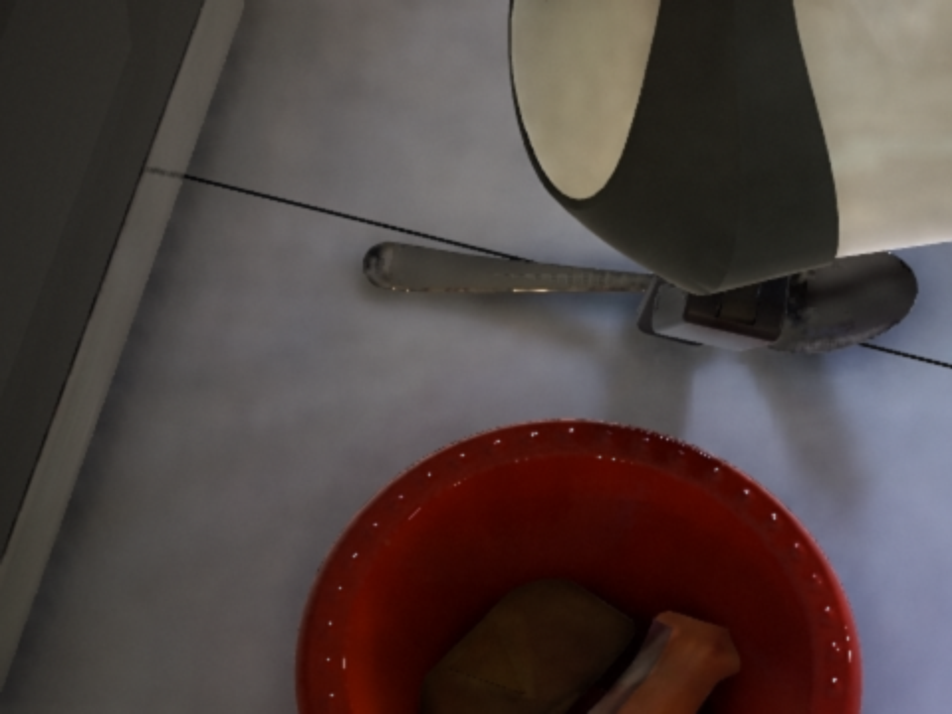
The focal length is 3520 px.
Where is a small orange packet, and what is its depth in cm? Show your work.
Location: (663, 659)
Opposite edges: (636, 656), (701, 702)
Size in the image = √((701 - 636)² + (702 - 656)²) = 80 px
Actual size ≈ 2.2 cm
Distance from the camera = focal length · actual size / size in the image = 3520 · 2.2 / 80 = 96.8 cm
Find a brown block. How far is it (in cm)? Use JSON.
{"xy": [504, 649], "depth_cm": 97.6}
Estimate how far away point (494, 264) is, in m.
1.048
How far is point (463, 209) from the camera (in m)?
1.062
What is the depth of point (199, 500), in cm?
100.8
